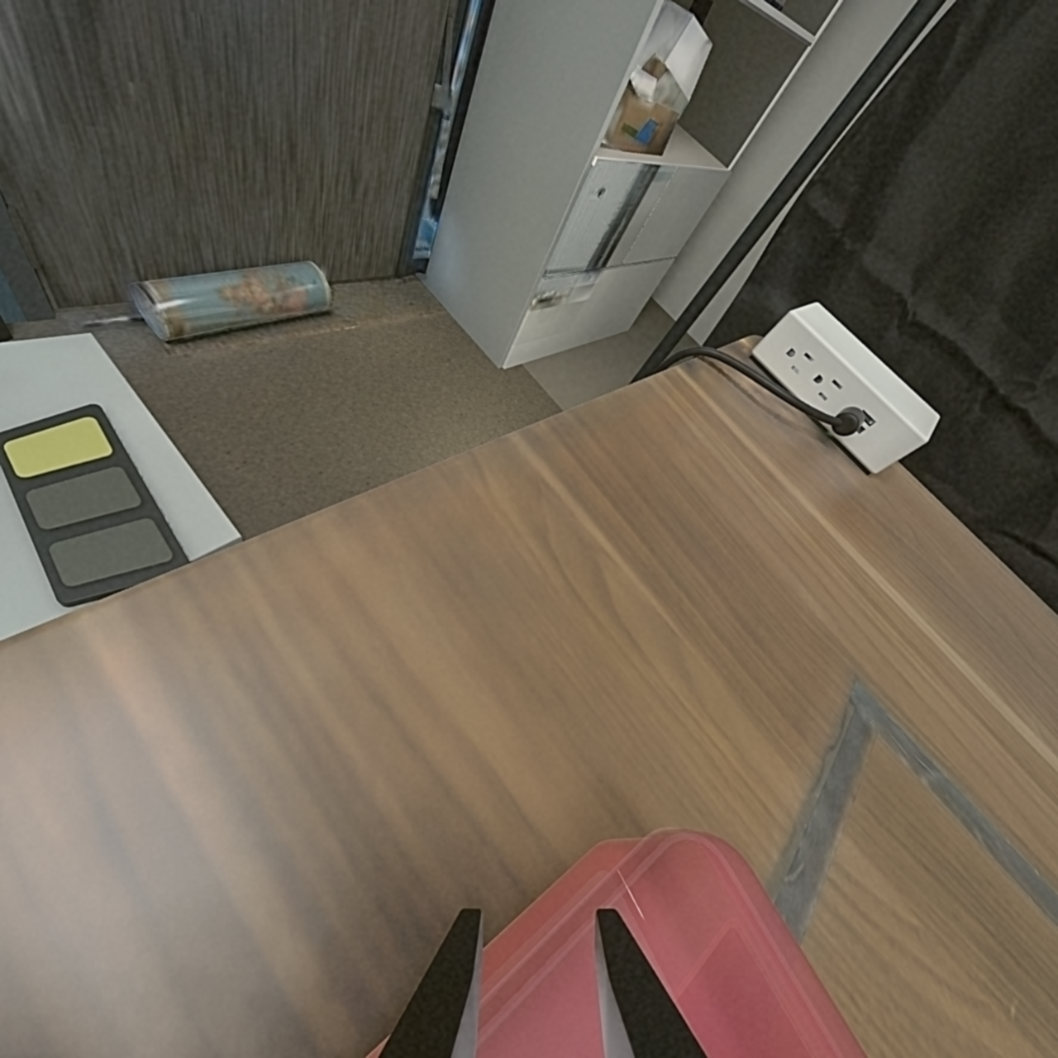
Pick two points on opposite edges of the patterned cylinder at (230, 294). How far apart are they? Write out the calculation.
Physical size ≈ 13.9 cm
Edges: (228, 271), (235, 326)
Apparent size = √((235 − 228)² + (326 − 271)²) = 55 px
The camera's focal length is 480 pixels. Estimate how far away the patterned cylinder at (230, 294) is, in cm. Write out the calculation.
Distance from the camera = focal length × physical size / apparent size = 480 × 13.9 / 55 = 121.3 cm
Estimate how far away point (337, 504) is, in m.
0.184
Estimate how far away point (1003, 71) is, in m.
0.357
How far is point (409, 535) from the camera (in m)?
0.190
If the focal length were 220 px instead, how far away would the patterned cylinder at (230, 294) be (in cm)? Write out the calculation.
Distance from the camera = focal length × physical size / apparent size = 220 × 13.9 / 55 = 55.6 cm
